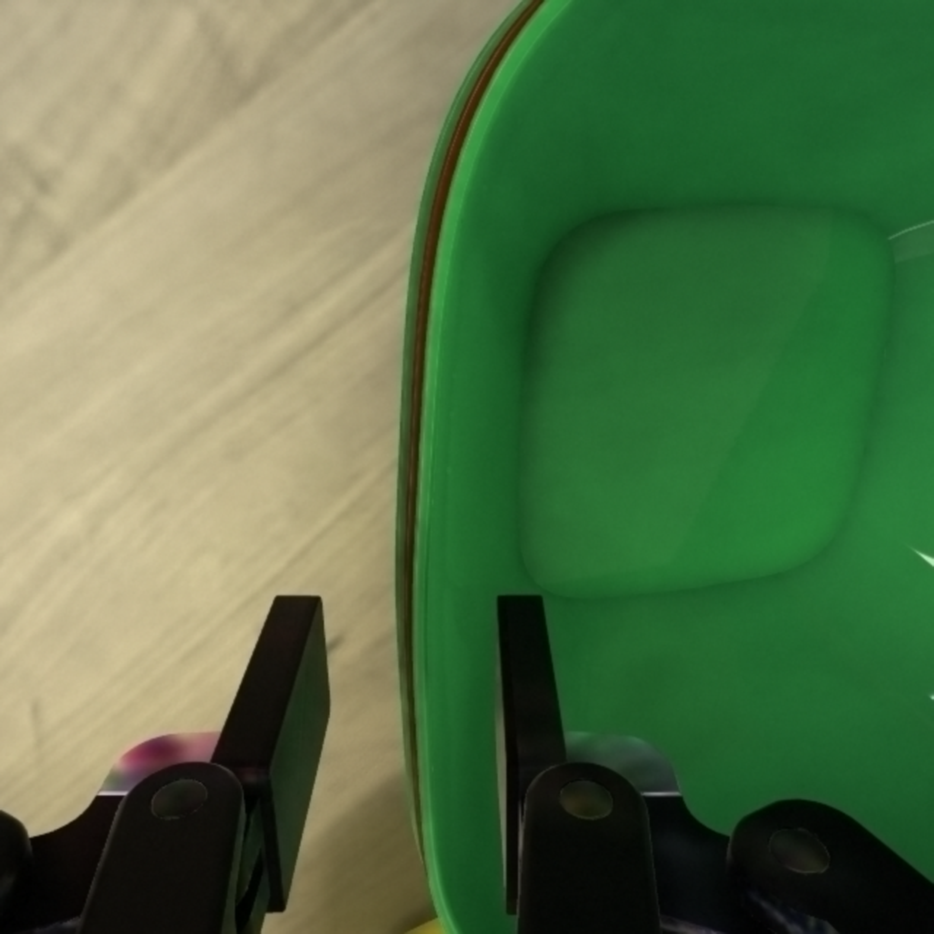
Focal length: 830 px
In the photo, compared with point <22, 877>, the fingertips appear higher.
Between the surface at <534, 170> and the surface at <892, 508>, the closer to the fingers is the surface at <534, 170>.
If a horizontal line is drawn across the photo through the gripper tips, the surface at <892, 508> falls above it.
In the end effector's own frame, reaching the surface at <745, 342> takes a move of 3.2 in right, 0.9 in up and 4.2 in forward.
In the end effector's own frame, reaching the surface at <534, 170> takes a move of 0.8 in right, 2.7 in up and 2.2 in forward.
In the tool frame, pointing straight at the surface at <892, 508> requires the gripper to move down.
